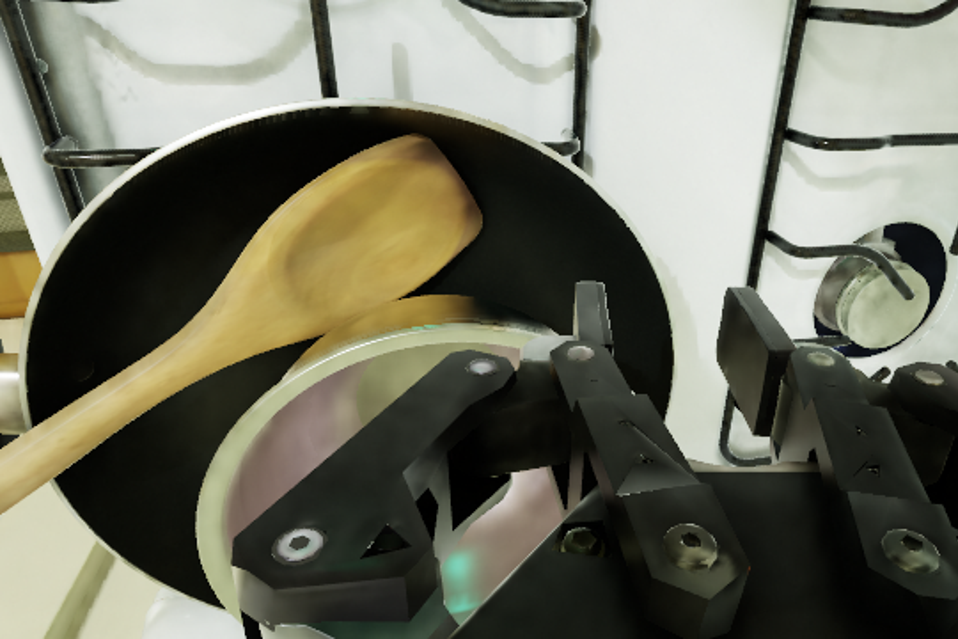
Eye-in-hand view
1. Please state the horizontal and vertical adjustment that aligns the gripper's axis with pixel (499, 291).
left: 0.054 meters, then down: 0.049 meters
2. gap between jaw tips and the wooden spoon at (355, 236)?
about 0.151 meters
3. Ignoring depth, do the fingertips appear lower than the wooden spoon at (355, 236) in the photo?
yes
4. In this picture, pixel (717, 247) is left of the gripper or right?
right
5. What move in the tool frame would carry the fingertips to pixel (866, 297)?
right: 0.173 meters, then down: 0.093 meters, then forward: 0.224 meters
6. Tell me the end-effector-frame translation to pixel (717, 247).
right: 0.064 meters, then down: 0.047 meters, then forward: 0.191 meters
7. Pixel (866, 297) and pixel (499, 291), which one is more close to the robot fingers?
pixel (499, 291)
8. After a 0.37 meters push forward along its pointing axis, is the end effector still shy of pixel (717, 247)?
no
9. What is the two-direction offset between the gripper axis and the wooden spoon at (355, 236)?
left: 0.110 meters, then down: 0.011 meters
